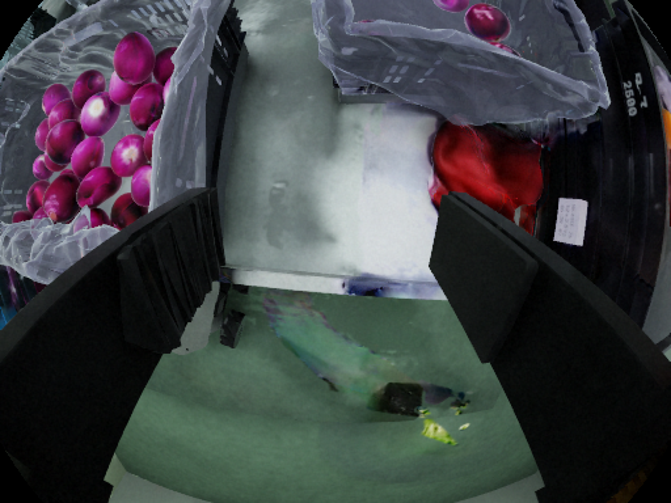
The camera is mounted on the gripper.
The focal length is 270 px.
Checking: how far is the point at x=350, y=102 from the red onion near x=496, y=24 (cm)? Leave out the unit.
32.9
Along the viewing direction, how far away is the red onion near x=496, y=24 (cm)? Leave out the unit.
29.0
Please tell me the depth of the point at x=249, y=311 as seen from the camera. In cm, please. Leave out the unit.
126.9
